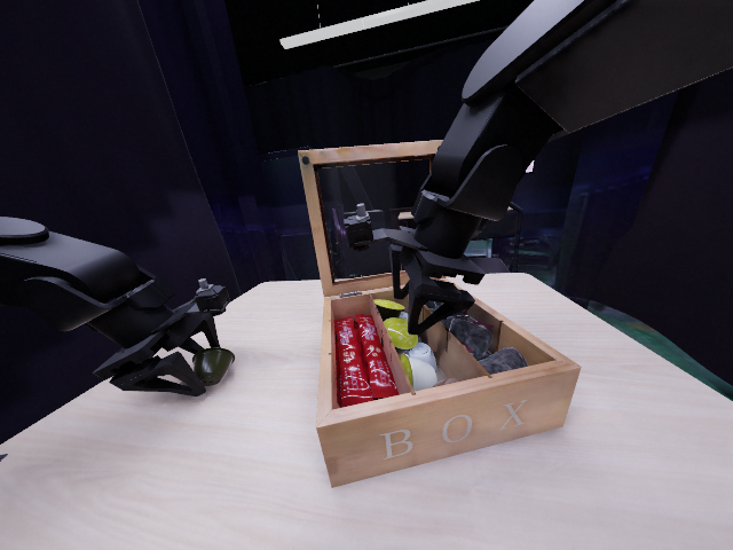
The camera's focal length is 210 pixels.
The camera depth at the green capsule at [210, 371] is 29.1 centimeters.
The range from the camera to the red stick sachet at [368, 331] is 32.0 centimeters.
The depth of point [605, 135] is 102.4 centimeters.
